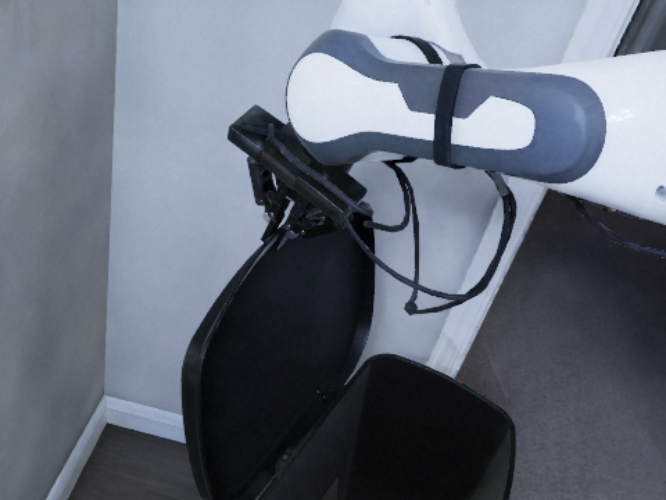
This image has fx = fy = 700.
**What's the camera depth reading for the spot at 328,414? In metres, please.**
Maybe 0.97 m.

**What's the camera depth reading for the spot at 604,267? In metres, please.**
Maybe 2.46 m.

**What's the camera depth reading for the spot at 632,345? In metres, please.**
Maybe 2.15 m.

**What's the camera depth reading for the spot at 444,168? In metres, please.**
Maybe 1.05 m.

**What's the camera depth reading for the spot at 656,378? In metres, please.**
Maybe 2.06 m.

